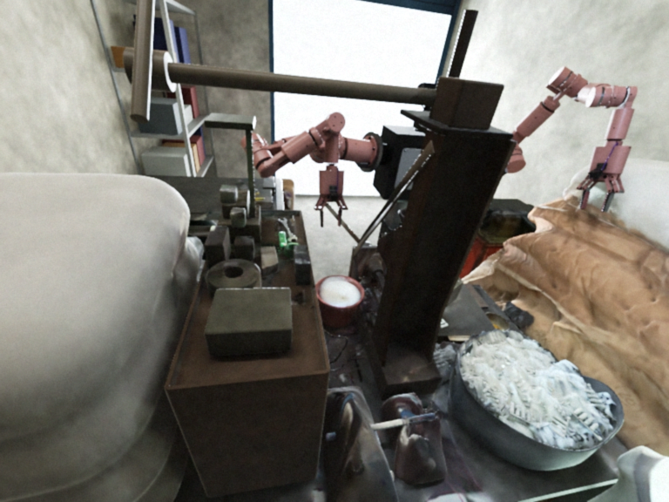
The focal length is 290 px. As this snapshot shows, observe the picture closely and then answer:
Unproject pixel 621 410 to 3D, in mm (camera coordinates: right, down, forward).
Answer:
(740, 410, 748)

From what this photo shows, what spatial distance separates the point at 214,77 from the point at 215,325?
427 mm

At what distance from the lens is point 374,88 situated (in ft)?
1.85

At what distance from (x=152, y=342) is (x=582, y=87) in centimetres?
151.8

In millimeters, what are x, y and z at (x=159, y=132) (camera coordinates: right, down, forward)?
(-1339, -912, 2226)

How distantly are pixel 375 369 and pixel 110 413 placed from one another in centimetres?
69.9

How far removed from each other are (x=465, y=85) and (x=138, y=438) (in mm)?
807

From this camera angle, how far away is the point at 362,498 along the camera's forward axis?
0.60 meters

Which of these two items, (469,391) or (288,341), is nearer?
(288,341)

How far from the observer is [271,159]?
891 millimetres

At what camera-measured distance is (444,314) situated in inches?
42.37

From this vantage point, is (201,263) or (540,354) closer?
(540,354)

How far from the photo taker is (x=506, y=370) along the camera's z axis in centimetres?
81.2

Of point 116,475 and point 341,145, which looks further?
point 341,145

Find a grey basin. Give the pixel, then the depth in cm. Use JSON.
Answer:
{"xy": [486, 430], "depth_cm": 74.0}

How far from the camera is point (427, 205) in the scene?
67.7 centimetres

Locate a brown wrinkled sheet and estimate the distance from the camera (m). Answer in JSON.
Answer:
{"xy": [621, 291], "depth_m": 0.916}

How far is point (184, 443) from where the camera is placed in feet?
2.10

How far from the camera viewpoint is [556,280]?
3.728ft
